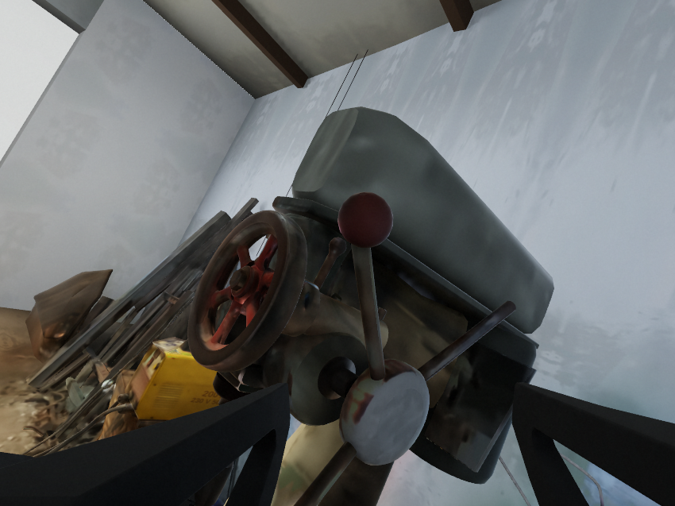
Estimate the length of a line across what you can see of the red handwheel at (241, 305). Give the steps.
Real span ~ 12.9 cm
Edge pixels: (210, 369), (286, 216)
Apparent span = sqrt((286 - 210)**2 + (369 - 216)**2) = 171 px
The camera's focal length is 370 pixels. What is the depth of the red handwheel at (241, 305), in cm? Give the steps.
Depth = focal length * real span / apparent span = 370 * 12.9 / 171 = 27.9 cm
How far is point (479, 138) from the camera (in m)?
1.376
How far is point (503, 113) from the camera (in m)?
1.341
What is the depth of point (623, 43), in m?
1.125
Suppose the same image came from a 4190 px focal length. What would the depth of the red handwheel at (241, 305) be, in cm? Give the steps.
Depth = focal length * real span / apparent span = 4190 * 12.9 / 171 = 316.1 cm
